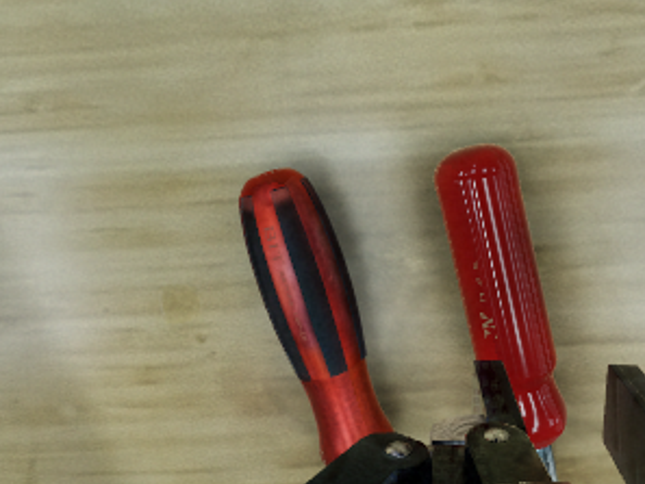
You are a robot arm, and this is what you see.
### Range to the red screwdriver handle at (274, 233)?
21.0 centimeters

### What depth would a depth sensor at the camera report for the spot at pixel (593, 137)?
21.7 centimeters

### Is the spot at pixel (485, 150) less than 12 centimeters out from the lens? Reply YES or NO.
NO

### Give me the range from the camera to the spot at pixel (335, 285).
21.6 centimeters

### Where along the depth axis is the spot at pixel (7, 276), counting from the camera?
26.3 centimeters

